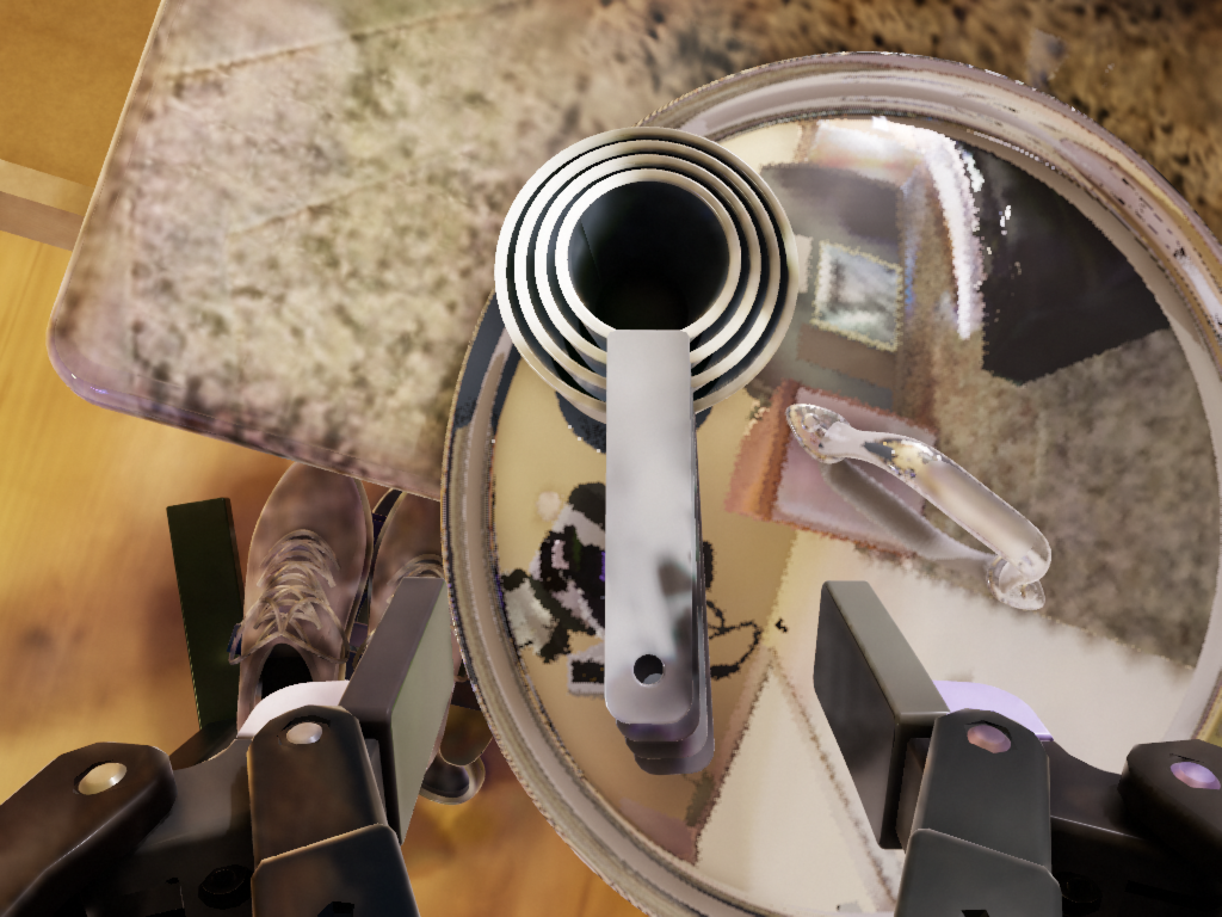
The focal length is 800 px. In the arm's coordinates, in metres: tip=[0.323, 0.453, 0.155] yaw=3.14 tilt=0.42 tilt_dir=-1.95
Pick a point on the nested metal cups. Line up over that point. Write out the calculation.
Nested metal cups: pixel (624, 302)
Spot straight below the gripper: (563, 567)
Offset right in the picture ≈ 0.017 m
Offset up in the picture ≈ 0.081 m
Picture right, in the arm's axes = (cos(yaw), sin(yaw)) = (cos(3.14), sin(3.14)) = (-1.000, 0.002)
Picture up, in the arm's axes = (-sin(yaw), cos(yaw)) = (-0.002, -1.000)
Move = offset right × picture right + offset up × picture up = 0.017 × (-1.000, 0.002) + 0.081 × (-0.002, -1.000) = (-0.017, -0.081) m
Target = tip + move = (0.323, 0.453) + (-0.017, -0.081) = (0.306, 0.372) m
Distance to move = √((-0.017)² + (-0.081)²) = 0.083 m
Lined up to begin with (within 0.02 m)? 0.083 ≥ 0.02, so no
